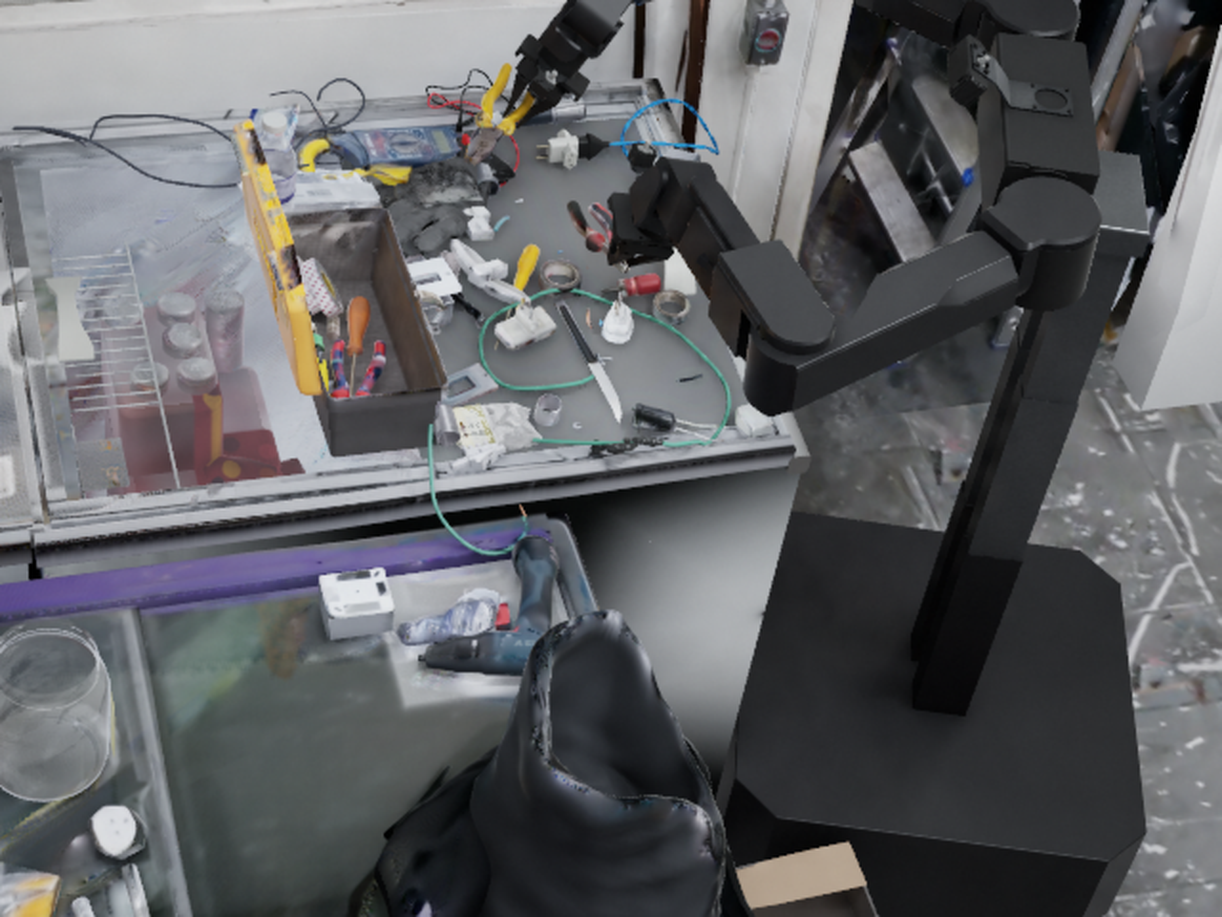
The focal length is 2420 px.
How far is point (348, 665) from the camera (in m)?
2.776
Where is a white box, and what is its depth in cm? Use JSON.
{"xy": [350, 608], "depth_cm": 277.7}
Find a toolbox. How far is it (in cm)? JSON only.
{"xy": [405, 411], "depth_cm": 287.3}
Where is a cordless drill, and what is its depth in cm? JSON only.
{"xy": [535, 589], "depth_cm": 282.5}
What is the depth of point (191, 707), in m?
2.707
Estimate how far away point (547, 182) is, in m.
3.338
